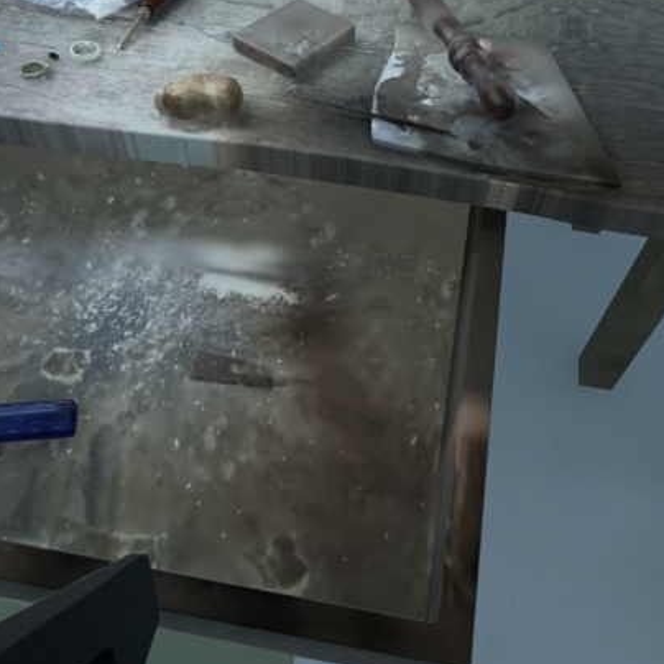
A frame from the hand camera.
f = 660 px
the blue rectangular block at pixel (x=45, y=421) offset from the gripper tips along pointing direction ... 10.2 inches
lateral correction for the blue rectangular block at pixel (x=45, y=421) ... left
lateral correction for the surface at (x=265, y=526) ... left by 4.2 inches
the surface at (x=20, y=464) L/R of the fingertips ... left
gripper advance to level with the surface at (x=20, y=464) ... 9.6 inches
tool tip to the surface at (x=178, y=467) ... 13.7 inches
